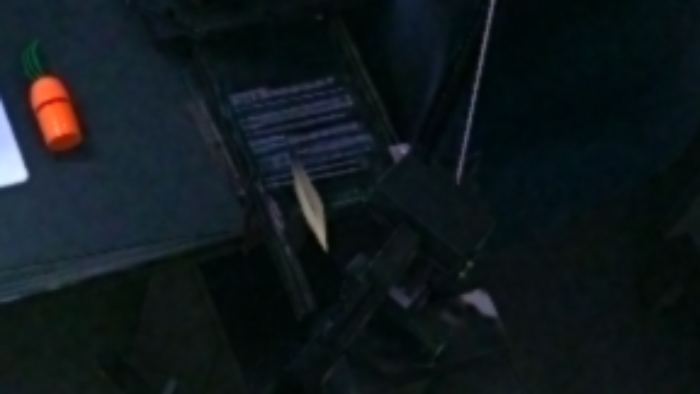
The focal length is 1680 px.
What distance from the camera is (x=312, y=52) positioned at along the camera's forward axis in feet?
6.39

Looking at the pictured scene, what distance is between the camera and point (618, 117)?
5.358 feet

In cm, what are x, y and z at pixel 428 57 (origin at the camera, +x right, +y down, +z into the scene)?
(8.7, -15.3, 184.4)

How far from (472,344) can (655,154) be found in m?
0.28

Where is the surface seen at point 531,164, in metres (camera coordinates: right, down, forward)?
(0.186, -0.034, 1.733)

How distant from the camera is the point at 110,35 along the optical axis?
6.227 ft

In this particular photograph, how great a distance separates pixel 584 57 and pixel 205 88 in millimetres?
486

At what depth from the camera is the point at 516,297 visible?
2.03 m

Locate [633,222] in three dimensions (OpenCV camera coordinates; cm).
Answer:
(35.7, 3.2, 212.6)

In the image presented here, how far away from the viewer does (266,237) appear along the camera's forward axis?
1803 mm

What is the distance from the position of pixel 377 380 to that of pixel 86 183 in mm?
393

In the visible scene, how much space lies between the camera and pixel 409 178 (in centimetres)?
140.5

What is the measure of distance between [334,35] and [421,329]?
47.7cm

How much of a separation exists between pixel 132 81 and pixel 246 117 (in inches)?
5.26

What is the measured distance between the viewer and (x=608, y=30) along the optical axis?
1541 mm

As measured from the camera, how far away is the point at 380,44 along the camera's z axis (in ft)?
6.65

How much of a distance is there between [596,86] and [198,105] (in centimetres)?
48.4

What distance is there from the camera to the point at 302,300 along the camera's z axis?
175.9 centimetres
